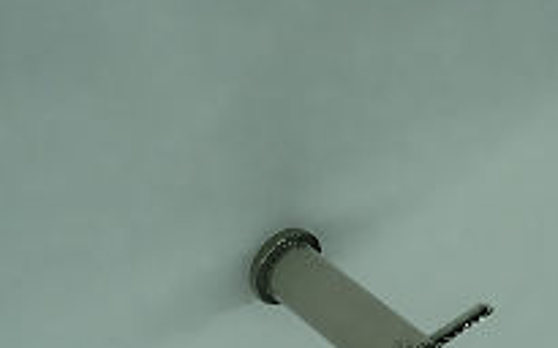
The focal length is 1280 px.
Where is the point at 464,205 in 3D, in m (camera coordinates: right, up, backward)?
(0.065, -0.011, -0.451)

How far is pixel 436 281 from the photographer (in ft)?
1.513

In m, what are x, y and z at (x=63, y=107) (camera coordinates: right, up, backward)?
(-0.054, 0.017, -0.326)

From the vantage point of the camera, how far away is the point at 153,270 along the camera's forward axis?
1.216 ft

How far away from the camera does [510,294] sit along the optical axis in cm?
49.7

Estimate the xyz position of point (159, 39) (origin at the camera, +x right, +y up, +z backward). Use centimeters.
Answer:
(-3.1, 3.5, -33.5)

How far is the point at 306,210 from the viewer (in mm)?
400

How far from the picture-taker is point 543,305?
1.692 ft

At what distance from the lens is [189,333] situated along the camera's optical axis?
392mm

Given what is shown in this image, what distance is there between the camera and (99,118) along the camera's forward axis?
0.334 metres

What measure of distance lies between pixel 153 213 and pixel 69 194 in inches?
1.18

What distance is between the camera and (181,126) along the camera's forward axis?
0.353 meters

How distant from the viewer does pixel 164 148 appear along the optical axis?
353mm

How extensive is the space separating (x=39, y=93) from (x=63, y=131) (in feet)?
0.045
